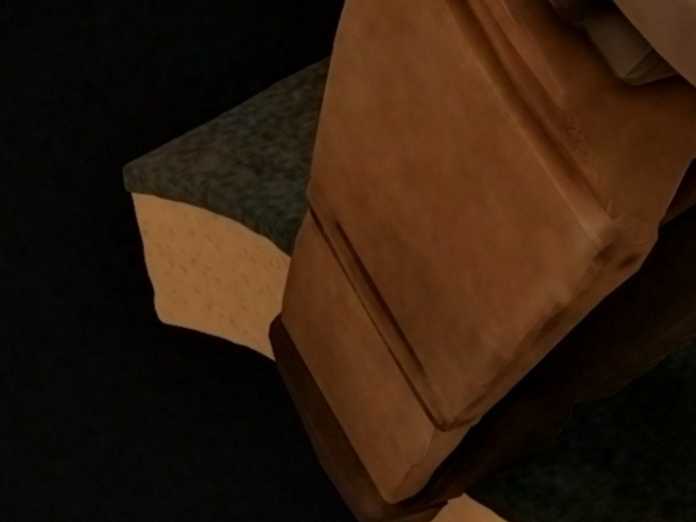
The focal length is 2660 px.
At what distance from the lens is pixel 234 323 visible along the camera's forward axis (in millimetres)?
377

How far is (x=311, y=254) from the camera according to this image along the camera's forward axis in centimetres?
30.9

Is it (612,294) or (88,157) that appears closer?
(612,294)

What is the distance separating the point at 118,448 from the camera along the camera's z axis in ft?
1.936

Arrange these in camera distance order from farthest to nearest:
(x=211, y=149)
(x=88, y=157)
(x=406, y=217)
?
1. (x=88, y=157)
2. (x=211, y=149)
3. (x=406, y=217)

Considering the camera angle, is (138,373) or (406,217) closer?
(406,217)

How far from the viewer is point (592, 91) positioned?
0.813ft

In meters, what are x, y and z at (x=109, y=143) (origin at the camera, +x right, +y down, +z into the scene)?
(-0.059, -0.029, 0.653)

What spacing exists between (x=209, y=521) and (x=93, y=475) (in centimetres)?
3.0

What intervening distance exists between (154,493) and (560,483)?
0.281 metres

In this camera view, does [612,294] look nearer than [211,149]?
Yes

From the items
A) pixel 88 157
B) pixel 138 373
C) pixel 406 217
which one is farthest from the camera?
pixel 88 157

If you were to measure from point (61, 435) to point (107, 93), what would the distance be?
107mm

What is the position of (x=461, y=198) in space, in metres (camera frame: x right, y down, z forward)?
(0.012, -0.006, 0.271)

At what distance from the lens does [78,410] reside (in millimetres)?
599

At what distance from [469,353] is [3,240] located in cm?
36.9

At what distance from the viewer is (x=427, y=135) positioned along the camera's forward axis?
0.273 m

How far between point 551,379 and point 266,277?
8.0 cm

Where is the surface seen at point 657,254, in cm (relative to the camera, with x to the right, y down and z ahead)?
(3.3, -0.1, 28.1)

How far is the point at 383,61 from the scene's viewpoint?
0.906ft

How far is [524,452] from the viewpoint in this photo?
30.6 centimetres

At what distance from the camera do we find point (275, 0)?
67.9 cm
